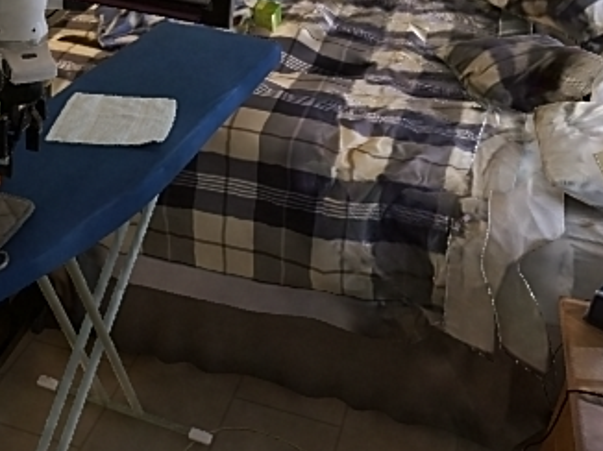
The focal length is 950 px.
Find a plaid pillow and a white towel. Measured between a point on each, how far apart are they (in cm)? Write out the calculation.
Plaid pillow: pixel (583, 28), depth ≈ 285.1 cm
White towel: pixel (148, 113), depth ≈ 196.1 cm
Offset in the image plane ≈ 125.4 cm
Depth offset = 285.1 - 196.1 = 89.0 cm
Straight-line distance = √(offset in the image plane² + depth offset²) = √(125.4² + 89.0²) = 153.8 cm
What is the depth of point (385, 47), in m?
2.923
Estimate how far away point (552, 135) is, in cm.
231.1
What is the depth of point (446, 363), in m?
2.416
